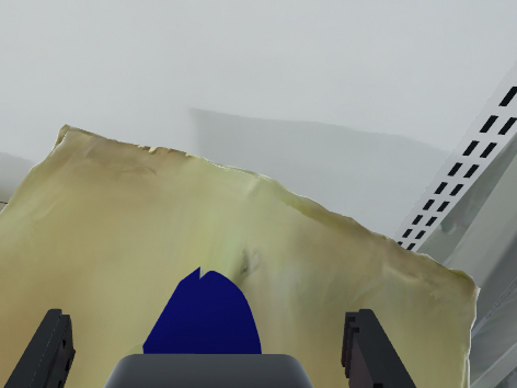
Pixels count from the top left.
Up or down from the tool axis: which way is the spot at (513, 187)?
down

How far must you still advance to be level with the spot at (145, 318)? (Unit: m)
about 0.041 meters

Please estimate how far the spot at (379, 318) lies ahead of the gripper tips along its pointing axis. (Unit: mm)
about 53 millimeters

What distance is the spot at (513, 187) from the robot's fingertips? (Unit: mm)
about 373 millimeters

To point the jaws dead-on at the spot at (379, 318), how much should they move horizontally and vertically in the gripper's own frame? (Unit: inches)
2.6 inches to the right, then 1.4 inches down

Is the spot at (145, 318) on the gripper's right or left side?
left

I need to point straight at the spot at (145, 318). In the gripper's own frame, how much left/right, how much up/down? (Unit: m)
0.024 meters to the left, then 0.027 meters down

